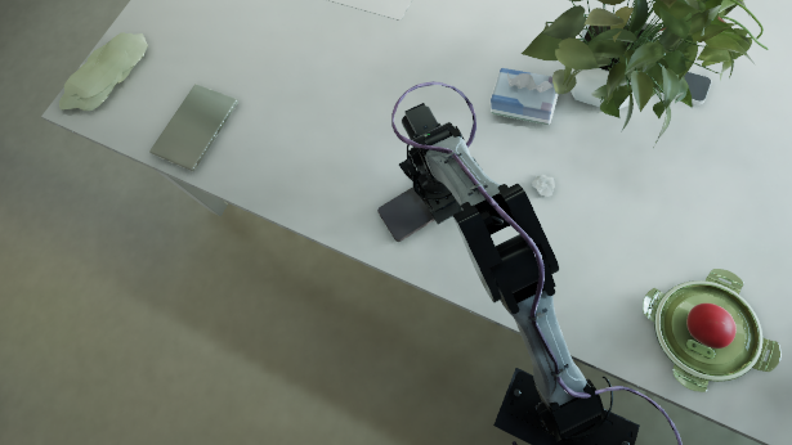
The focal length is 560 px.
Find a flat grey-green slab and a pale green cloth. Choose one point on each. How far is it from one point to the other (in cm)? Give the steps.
Flat grey-green slab: at (186, 131), depth ≈ 129.9 cm
Pale green cloth: at (92, 77), depth ≈ 139.3 cm
Gap across the image ≈ 30.2 cm
Depth gap = 139.3 − 129.9 = 9.4 cm
Straight-line distance = √(gap across the image² + depth gap²) = √(30.2² + 9.4²) = 31.6 cm
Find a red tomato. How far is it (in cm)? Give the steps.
Location: (721, 329)
Edges: (696, 340), (726, 311)
Size in pixels = √((726 − 696)² + (340 − 311)²) = 42 px
True size ≈ 6.6 cm
Depth = focal length × true size / size in pixels = 560 × 6.6 / 42 = 88.0 cm
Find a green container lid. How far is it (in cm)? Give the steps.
Location: (748, 356)
Edges: (664, 352), (753, 310)
Size in pixels = √((753 − 664)² + (352 − 310)²) = 98 px
True size ≈ 16.4 cm
Depth = focal length × true size / size in pixels = 560 × 16.4 / 98 = 93.7 cm
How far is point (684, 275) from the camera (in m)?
0.994
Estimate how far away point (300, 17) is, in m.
1.399
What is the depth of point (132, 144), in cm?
132.8
